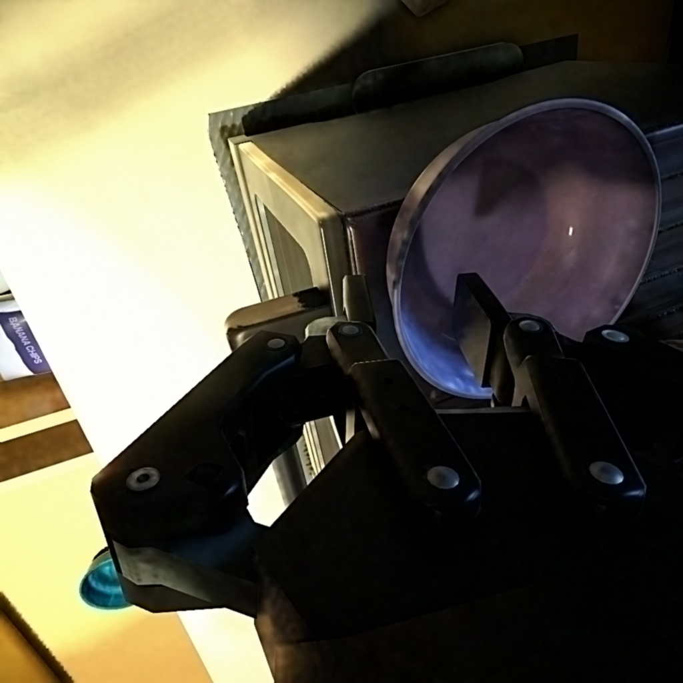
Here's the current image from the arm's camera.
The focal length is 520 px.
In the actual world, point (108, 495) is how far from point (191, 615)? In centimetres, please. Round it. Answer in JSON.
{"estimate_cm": 68}
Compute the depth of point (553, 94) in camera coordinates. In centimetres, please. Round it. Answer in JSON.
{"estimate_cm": 34}
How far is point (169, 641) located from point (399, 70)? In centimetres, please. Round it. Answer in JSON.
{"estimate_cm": 104}
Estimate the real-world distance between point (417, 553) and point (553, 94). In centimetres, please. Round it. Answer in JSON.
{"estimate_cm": 36}
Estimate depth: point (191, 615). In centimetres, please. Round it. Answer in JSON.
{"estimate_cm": 66}
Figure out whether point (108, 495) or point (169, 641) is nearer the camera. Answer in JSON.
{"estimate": "point (108, 495)"}
